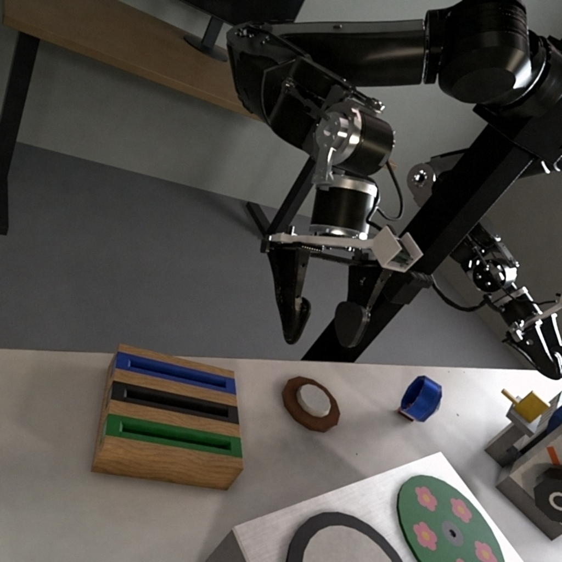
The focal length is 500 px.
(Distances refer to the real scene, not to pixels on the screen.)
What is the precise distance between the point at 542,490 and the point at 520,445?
0.15 m

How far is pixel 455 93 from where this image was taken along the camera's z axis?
580 millimetres

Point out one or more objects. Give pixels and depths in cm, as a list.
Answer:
- green disc (426, 512): 47.4 cm
- rack (182, 398): 51.6 cm
- blue octagonal cylinder (420, 395): 70.2 cm

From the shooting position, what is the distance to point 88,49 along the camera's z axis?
54.50 inches

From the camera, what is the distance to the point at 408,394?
0.76 metres

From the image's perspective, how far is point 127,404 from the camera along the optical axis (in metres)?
0.48

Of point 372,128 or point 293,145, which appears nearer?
point 372,128

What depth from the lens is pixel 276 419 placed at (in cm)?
61.6

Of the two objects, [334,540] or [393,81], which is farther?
[393,81]

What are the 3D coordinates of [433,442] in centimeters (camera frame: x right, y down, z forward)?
(22.7, 23.9, 73.7)

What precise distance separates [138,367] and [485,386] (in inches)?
27.53

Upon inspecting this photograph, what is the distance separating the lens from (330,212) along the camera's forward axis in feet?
1.52

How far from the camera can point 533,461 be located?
687 millimetres

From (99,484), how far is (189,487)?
0.09 m

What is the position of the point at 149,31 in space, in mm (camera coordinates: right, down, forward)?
(-488, -926, 1840)

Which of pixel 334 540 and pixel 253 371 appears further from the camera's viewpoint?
pixel 253 371

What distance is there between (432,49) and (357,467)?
50.2cm

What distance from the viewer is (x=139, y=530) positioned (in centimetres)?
43.3
